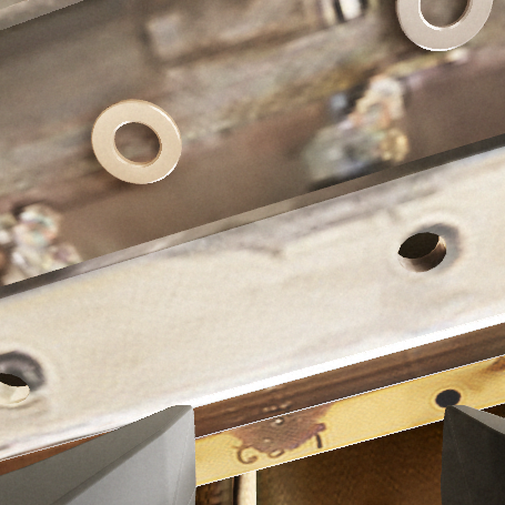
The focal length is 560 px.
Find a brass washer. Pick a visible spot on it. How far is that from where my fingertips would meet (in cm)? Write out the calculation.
Where the fingertips would meet: pixel (318, 449), depth ≈ 7.7 cm
Brass washer: pixel (117, 117), depth ≈ 14.2 cm
Ahead = object depth - fingertip depth = 14.2 - 7.7 = 6.5 cm
Right of the fingertips ≈ -4.8 cm
Down from the fingertips ≈ -5.5 cm
Straight-line distance = sqrt(ahead^2 + right^2 + down^2) = sqrt(6.5^2 + (-4.8)^2 + (-5.5)^2) = 9.8 cm
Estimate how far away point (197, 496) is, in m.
0.439
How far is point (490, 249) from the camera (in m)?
0.111
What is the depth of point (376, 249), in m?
0.109
